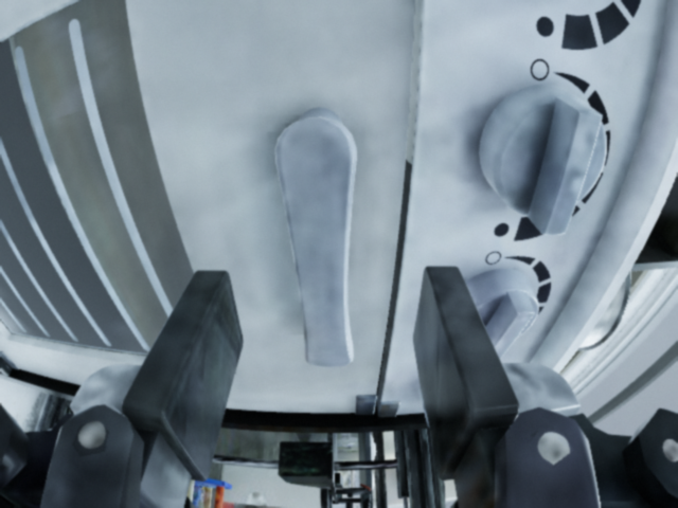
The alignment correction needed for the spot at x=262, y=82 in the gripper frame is 1.9 centimetres left and 4.7 centimetres up.
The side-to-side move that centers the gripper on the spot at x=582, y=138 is 6.4 centimetres right.
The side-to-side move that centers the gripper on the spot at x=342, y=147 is 0.3 centimetres right.
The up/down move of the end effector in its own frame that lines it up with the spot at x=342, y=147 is 3.2 centimetres up.
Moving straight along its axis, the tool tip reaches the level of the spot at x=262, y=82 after 3.7 centimetres.
